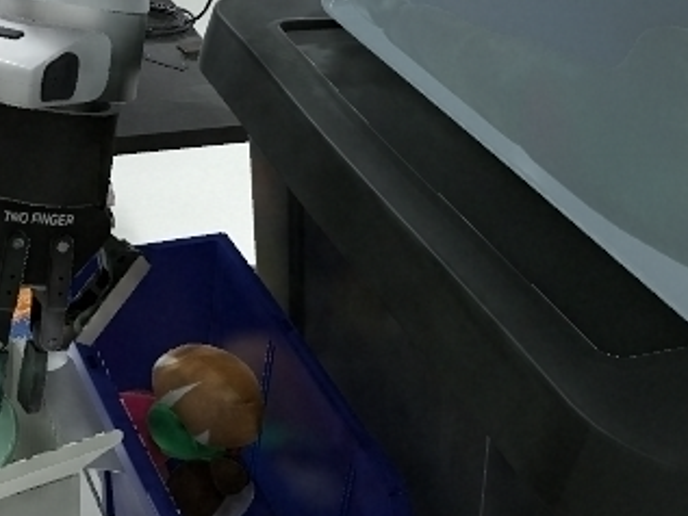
Question: Along the optical axis, what's the offset from the brown bread loaf at (233, 404) to point (176, 92)?
Answer: 0.538 meters.

Question: For my depth test, please say which of point (259, 304) and point (170, 92) is the farther object.
Answer: Point (170, 92).

Question: camera to point (150, 256) distance pls
Answer: 0.852 meters.

Question: i need the depth for point (231, 120)
Answer: 1.264 meters.

Question: Looking at this photo, what's the depth of point (363, 363)?
Answer: 0.748 meters.

Question: what is distance of point (259, 387) to the camera
Answer: 0.799 meters.

Question: I need the actual distance from point (231, 120) to point (150, 256), not the on-screen one.
Answer: 0.435 meters.

